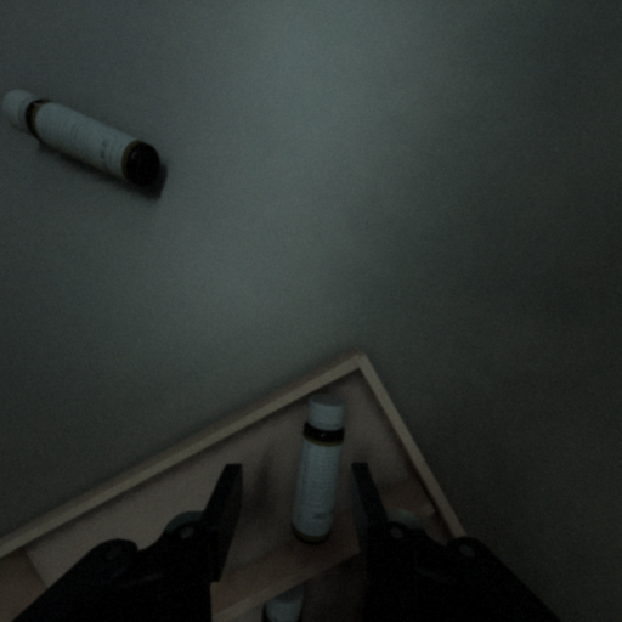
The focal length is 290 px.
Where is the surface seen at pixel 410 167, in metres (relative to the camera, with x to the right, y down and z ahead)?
(0.060, -0.088, 0.176)

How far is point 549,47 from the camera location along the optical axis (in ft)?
0.567

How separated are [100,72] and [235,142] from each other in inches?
3.63

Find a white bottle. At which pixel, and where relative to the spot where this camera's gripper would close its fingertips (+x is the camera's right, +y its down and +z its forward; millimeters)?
(61, 131), offset (-127, -176, 17)

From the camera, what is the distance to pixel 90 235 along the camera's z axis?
7.09 inches

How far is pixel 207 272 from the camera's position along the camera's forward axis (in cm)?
18.0

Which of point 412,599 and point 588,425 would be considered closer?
point 412,599

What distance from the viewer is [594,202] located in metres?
0.176

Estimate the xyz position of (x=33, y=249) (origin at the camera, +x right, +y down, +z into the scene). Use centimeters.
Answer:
(-17.3, -3.8, 18.1)

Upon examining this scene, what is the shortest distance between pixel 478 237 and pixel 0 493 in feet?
1.126

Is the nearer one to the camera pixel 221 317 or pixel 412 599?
pixel 412 599

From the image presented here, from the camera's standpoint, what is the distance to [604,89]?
6.83 inches

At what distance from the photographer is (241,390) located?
0.183 metres

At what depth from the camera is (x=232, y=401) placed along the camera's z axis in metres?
0.183

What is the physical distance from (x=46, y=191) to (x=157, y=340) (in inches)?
4.50

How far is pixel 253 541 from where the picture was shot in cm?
18.4

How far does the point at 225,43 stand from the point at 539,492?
0.339 meters
